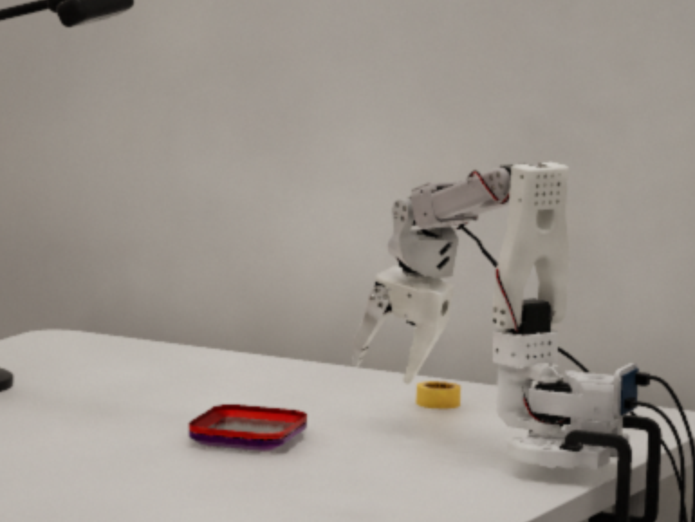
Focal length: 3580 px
Estimate the distance from the camera to the purple dish at x=219, y=439. In meters, please. Just the number. 3.14
Quick one: depth of the yellow tape at x=450, y=396 in meters? Just the number. 3.35
How far off is the spot at x=356, y=410 from whoever took this picture in meters? Just the number. 3.32
